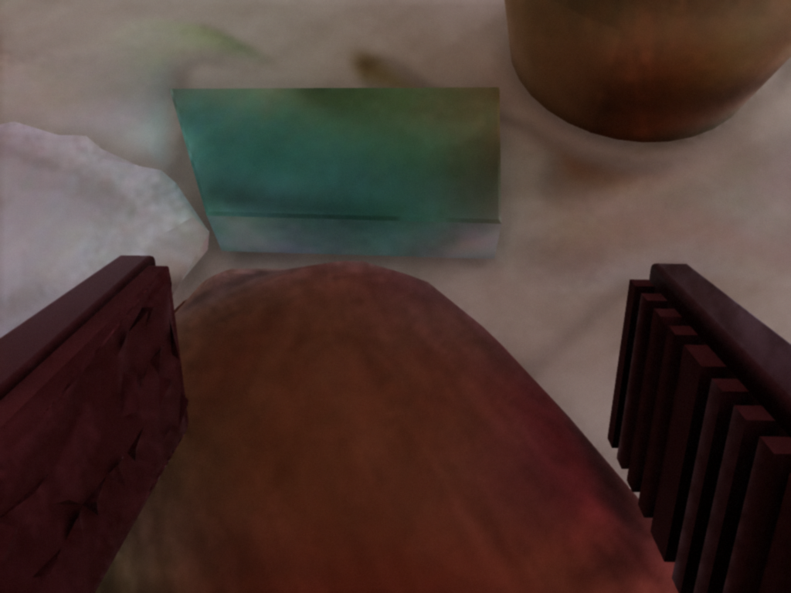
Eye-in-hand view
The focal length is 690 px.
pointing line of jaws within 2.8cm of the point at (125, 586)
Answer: no
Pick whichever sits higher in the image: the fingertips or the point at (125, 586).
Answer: the fingertips
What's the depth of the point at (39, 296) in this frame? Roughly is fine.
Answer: 15cm
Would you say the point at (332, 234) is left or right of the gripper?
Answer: left
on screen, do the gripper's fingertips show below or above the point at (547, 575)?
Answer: above
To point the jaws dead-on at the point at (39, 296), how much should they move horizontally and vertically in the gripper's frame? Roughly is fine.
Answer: 8cm left, 2cm down
